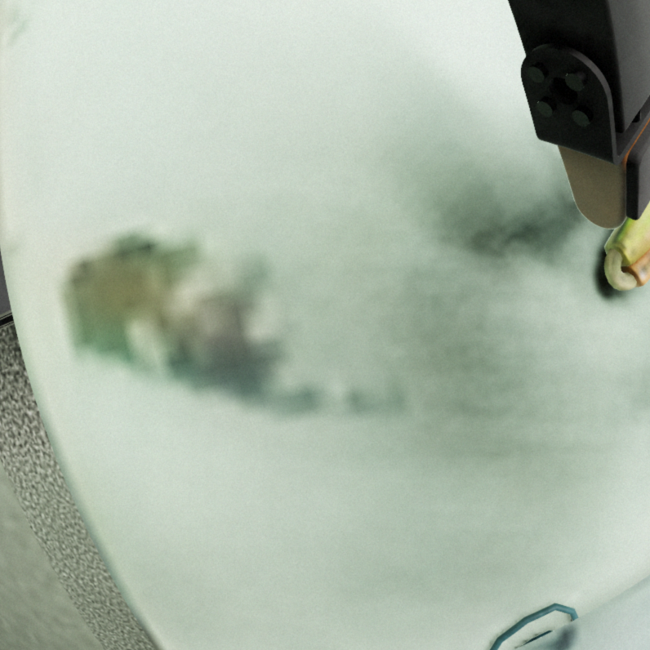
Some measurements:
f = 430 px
sensor-to-spot at (335, 102) distance = 107 mm
the spot at (549, 327) range from camera = 113 mm
range to the spot at (420, 240) = 111 mm
distance from the spot at (420, 240) to the spot at (270, 347) = 49 mm
sensor-to-spot at (270, 347) distance = 114 mm
